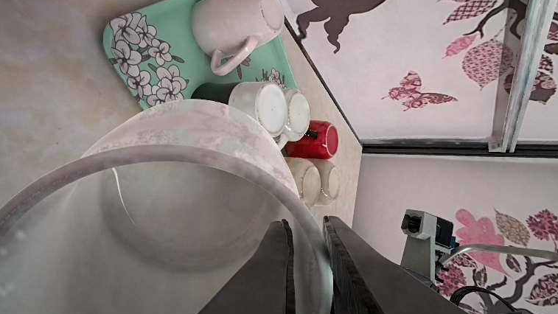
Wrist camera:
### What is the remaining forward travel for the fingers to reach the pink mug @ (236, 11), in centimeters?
28.1 cm.

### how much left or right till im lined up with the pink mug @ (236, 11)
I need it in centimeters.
Left: 6.2 cm.

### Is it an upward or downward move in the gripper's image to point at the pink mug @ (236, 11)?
Up.

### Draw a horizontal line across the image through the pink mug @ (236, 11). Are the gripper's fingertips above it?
No.

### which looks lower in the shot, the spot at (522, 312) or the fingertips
The spot at (522, 312).

